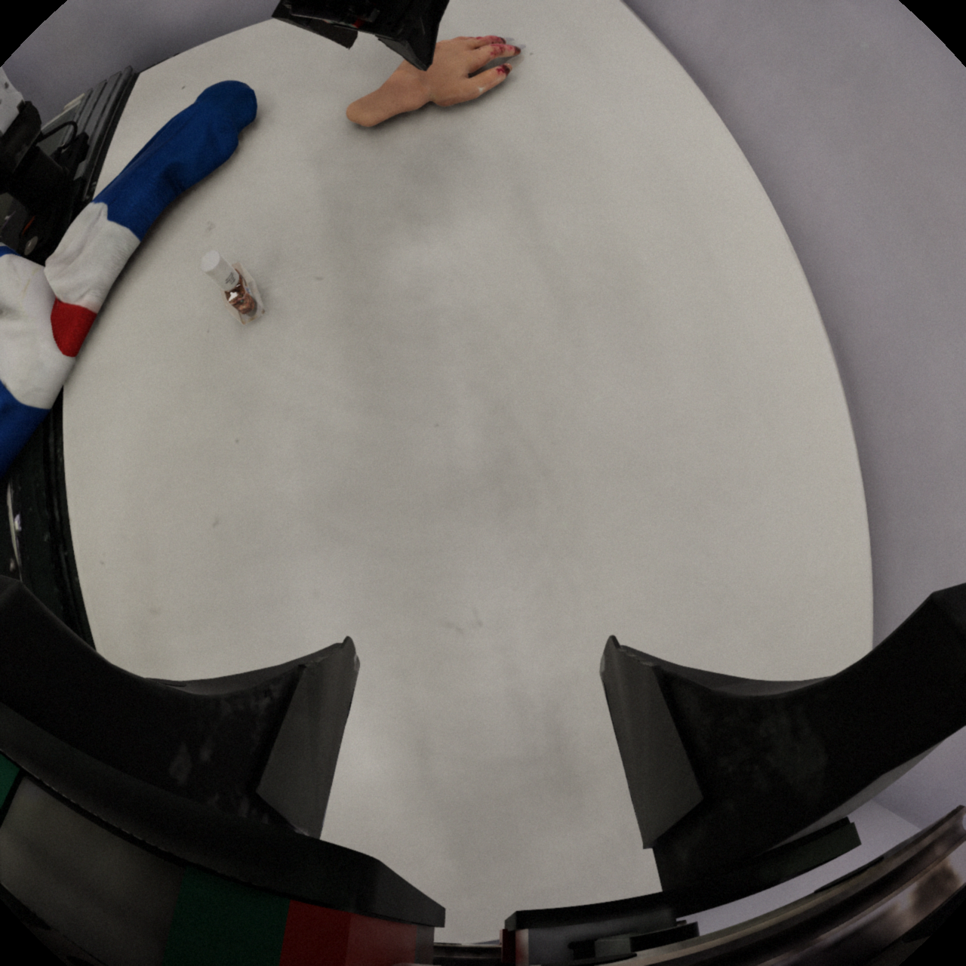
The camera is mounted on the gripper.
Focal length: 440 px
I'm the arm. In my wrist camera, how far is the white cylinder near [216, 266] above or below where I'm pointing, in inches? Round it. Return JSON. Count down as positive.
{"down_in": -4}
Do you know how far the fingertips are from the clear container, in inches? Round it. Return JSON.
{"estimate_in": 10}
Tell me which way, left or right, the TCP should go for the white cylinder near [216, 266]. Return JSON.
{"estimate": "left"}
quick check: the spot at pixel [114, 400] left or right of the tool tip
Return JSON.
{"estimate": "left"}
